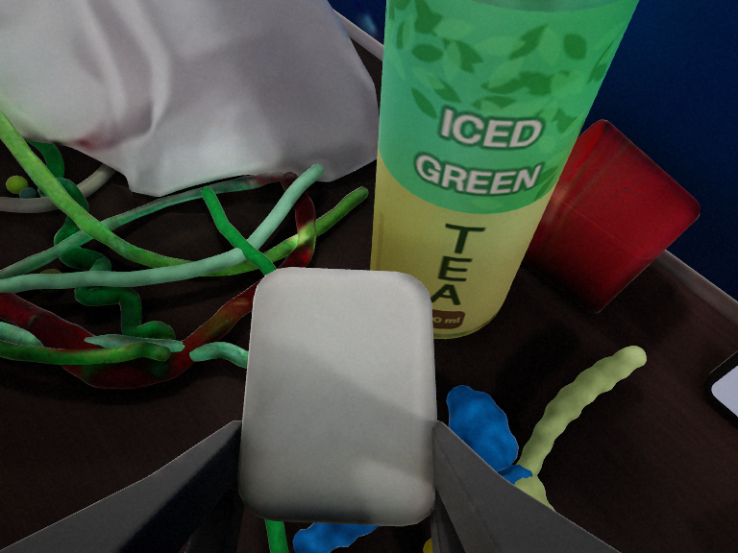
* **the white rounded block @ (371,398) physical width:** 4cm
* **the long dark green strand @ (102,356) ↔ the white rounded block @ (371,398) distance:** 14cm
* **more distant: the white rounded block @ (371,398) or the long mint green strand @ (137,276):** the long mint green strand
